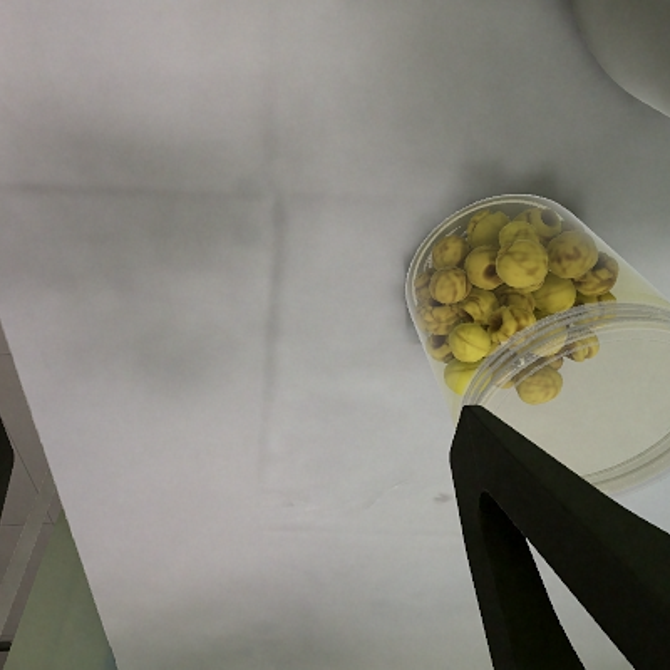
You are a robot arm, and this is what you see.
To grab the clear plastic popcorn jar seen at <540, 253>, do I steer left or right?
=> right
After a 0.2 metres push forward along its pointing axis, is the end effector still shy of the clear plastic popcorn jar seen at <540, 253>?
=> no
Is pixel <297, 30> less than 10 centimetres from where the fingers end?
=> no
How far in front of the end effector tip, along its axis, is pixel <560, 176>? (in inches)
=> approximately 8.0 inches
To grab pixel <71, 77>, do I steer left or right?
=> left
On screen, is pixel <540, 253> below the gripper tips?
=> no
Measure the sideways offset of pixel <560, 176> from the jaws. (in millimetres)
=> 156 millimetres right
